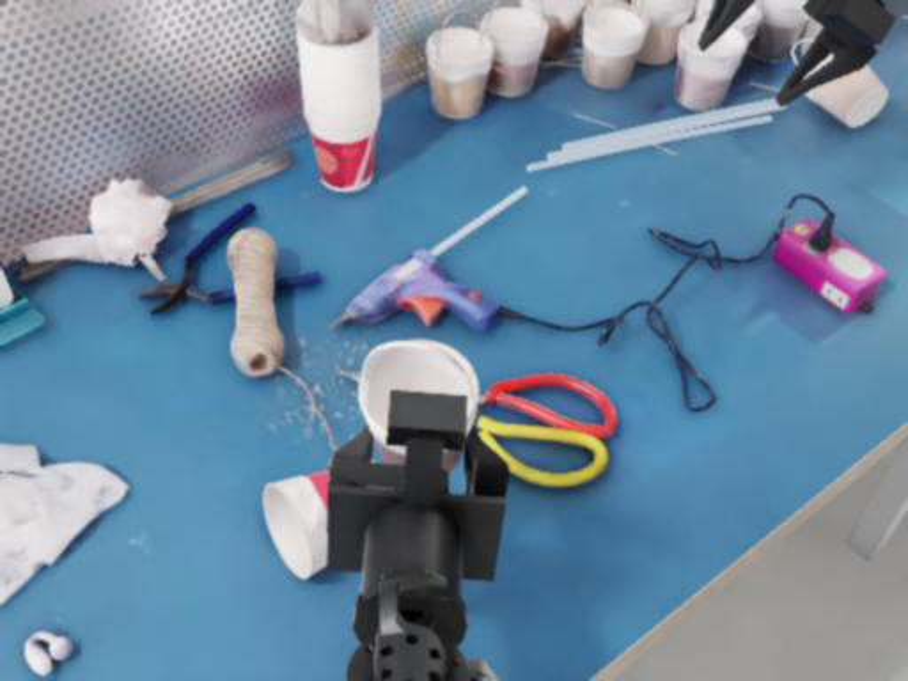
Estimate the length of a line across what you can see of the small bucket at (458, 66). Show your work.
True span ≈ 6.8 cm
Edges: (427, 63), (491, 63)
Span in pixels = 491 − 427 = 64 px
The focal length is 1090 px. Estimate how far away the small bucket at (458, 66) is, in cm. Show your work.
Depth = focal length × true span / span in pixels = 1090 × 6.8 / 64 = 115.8 cm
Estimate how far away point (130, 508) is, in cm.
84.3
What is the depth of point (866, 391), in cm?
96.5
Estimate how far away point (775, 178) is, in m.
1.16
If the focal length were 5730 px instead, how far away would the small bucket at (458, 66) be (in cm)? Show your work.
Depth = focal length × true span / span in pixels = 5730 × 6.8 / 64 = 608.8 cm
